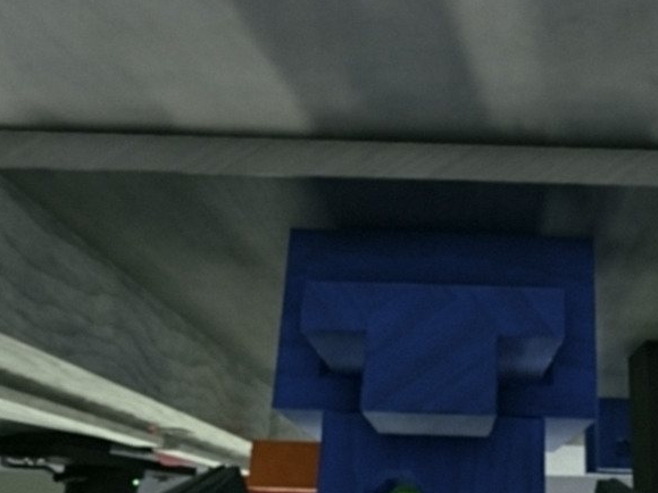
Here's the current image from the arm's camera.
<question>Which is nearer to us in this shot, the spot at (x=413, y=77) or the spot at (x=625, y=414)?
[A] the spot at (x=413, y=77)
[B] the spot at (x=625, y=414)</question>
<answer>[A]</answer>
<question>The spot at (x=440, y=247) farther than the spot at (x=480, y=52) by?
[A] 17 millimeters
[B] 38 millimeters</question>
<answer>[B]</answer>
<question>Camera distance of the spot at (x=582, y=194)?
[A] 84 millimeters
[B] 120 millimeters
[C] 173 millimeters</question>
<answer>[B]</answer>
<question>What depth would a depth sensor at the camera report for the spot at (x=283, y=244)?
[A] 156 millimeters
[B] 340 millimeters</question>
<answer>[A]</answer>
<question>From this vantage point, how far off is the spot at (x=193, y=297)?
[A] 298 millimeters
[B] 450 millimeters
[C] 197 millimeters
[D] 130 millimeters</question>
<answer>[C]</answer>
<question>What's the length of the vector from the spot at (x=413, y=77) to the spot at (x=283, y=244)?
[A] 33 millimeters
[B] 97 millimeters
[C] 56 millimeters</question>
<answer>[C]</answer>
